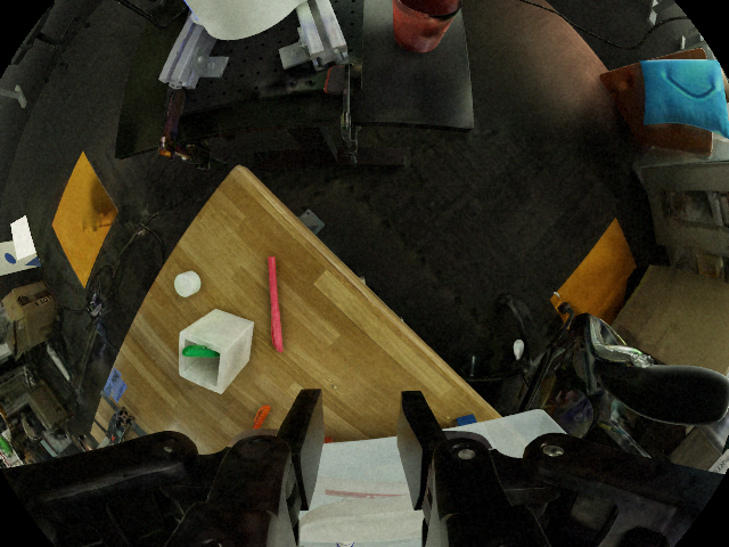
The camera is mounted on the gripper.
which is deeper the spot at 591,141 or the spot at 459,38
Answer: The spot at 591,141
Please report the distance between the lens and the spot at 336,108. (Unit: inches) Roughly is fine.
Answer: 13 in
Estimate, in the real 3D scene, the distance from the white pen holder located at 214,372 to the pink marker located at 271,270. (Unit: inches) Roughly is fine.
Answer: 6 in
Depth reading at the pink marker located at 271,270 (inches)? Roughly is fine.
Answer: 14 in
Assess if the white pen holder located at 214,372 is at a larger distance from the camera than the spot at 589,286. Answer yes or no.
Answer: No
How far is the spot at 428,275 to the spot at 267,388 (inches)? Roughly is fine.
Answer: 34 in
